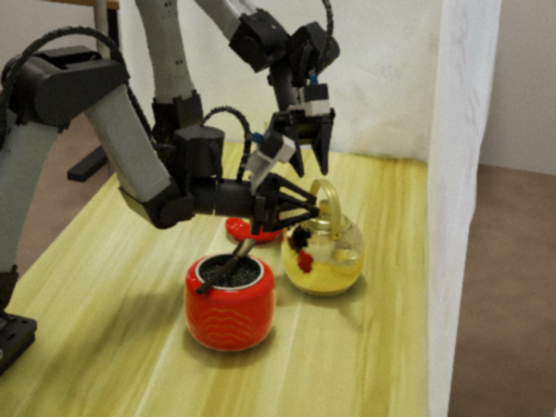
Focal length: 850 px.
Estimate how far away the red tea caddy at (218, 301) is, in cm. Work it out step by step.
True span ≈ 12.6 cm
Opposite edges: (183, 301), (275, 301)
Span in pixels = 275 - 183 = 92 px
Distance from the camera = focal length · true span / span in pixels = 850 · 12.6 / 92 = 116.4 cm
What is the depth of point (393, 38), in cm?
160.6
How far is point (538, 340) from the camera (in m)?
2.420
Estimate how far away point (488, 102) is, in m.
0.784
